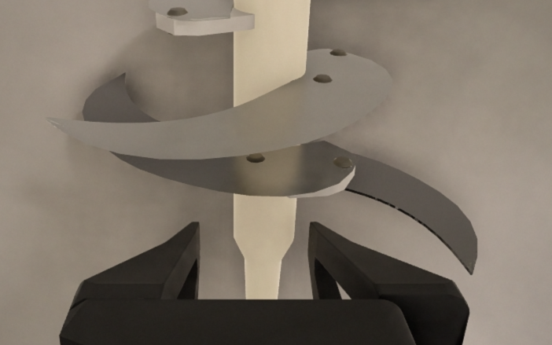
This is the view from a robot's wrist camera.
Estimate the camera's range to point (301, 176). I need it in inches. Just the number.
5.9
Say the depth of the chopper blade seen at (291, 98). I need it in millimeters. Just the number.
142
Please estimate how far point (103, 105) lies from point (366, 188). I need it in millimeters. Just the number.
96
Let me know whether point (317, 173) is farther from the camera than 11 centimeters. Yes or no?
Yes
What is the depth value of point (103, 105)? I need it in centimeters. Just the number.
18.0
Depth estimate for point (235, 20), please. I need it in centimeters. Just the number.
14.0
